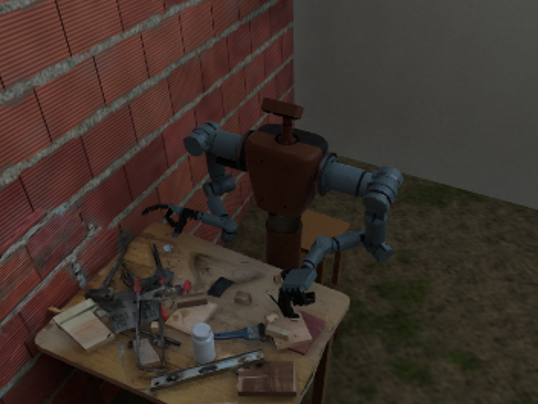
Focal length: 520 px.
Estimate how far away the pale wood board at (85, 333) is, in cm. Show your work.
Physical size ~ 11.0 cm
Edge pixels: (76, 342), (99, 321)
Apparent size = sqrt((99 - 76)**2 + (342 - 321)**2) = 31 px
Distance from the camera = focal length * physical size / apparent size = 520 * 11.0 / 31 = 184.5 cm
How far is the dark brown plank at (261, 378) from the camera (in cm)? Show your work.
Physical size ~ 18.4 cm
Edge pixels: (238, 378), (294, 378)
Apparent size = 294 - 238 = 56 px
Distance from the camera = focal length * physical size / apparent size = 520 * 18.4 / 56 = 170.9 cm
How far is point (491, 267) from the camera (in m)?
3.246
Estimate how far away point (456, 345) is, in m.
2.796
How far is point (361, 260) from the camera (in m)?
3.316
